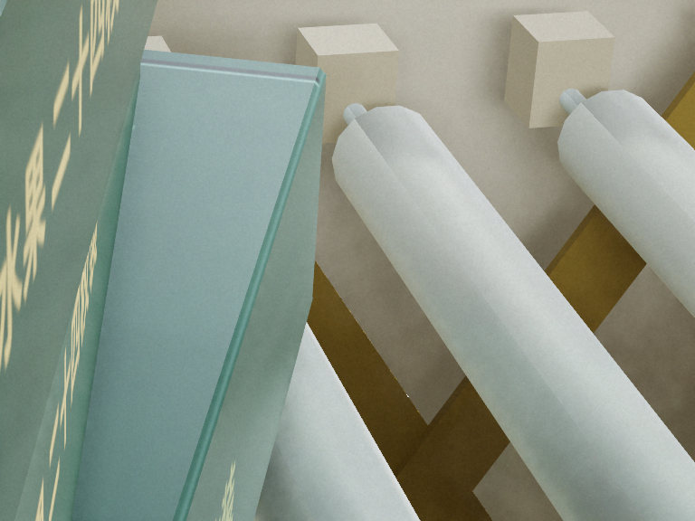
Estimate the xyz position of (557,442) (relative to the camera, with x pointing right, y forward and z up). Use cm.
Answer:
(5.2, 53.6, -4.5)

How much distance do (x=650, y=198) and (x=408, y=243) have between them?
0.080 metres

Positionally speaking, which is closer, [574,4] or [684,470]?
[684,470]

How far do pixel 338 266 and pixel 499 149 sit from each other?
0.258ft

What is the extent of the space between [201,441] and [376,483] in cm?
12.2

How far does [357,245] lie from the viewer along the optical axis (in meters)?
0.859

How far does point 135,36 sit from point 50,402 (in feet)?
0.243

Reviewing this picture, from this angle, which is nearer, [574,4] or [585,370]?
[585,370]

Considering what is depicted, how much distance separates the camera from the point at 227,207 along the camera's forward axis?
1.531ft

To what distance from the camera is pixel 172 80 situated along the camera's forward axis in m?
0.524

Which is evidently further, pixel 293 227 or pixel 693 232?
pixel 693 232

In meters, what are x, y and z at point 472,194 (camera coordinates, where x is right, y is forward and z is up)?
(0.037, 0.639, 0.020)

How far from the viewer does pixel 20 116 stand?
232mm

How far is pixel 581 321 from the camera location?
580 mm

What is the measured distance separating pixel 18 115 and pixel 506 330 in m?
0.353

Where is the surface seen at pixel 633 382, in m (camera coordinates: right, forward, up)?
(0.123, 0.933, -0.052)

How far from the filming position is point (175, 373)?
0.405 meters

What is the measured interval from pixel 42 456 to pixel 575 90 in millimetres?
466

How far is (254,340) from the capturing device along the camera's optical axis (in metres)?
0.442

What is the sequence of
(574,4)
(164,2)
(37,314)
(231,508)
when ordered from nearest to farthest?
(37,314), (231,508), (164,2), (574,4)

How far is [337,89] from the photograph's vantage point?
0.717 m

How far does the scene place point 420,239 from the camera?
2.053 feet

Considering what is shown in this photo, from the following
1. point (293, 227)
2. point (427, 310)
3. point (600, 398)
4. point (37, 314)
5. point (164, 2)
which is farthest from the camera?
point (164, 2)
